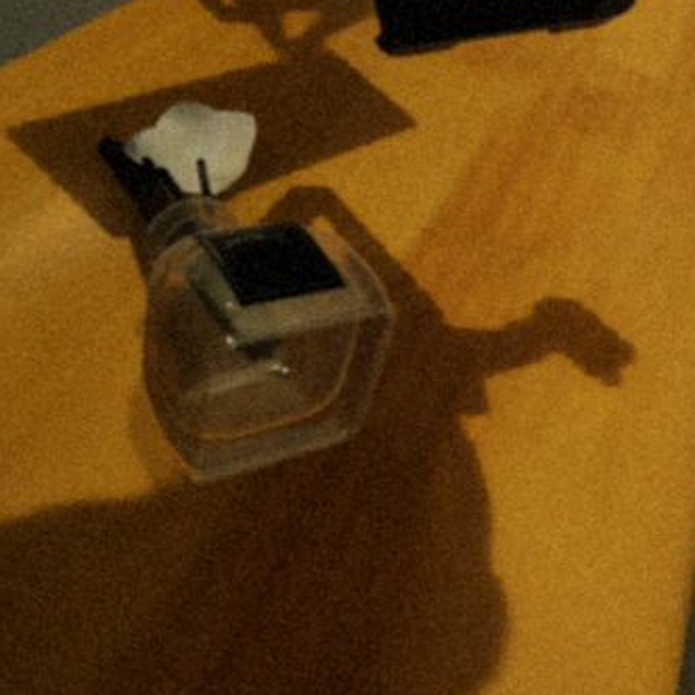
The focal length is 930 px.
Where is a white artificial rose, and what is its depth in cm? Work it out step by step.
Location: (218, 151)
Opposite edges: (140, 131), (248, 161)
Size in the image = sqrt((248 - 140)^2 + (161 - 131)^2) = 112 px
Actual size: about 3.8 cm
Distance = focal length * actual size / size in the image = 930 * 3.8 / 112 = 31.6 cm
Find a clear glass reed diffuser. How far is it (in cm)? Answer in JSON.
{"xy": [250, 335], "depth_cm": 21.7}
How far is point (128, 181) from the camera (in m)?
0.309
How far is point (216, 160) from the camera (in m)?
0.326
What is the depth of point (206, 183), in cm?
30.5
